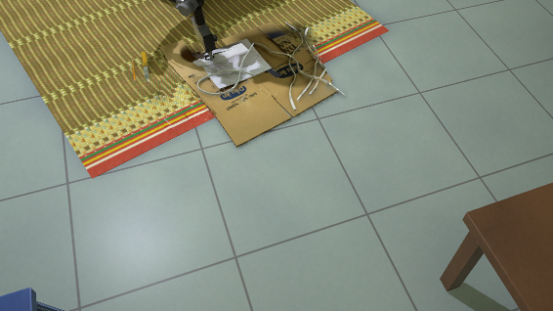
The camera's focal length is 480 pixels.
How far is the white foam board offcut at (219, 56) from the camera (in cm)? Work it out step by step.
Real span ≈ 24.9 cm
Endpoints: (197, 66), (245, 46)
Span in pixels = √((245 − 197)² + (66 − 46)²) = 52 px
Depth = focal length × real span / span in pixels = 480 × 24.9 / 52 = 229.8 cm
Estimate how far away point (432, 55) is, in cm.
235.6
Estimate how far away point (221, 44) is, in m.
2.302
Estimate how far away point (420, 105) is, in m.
2.141
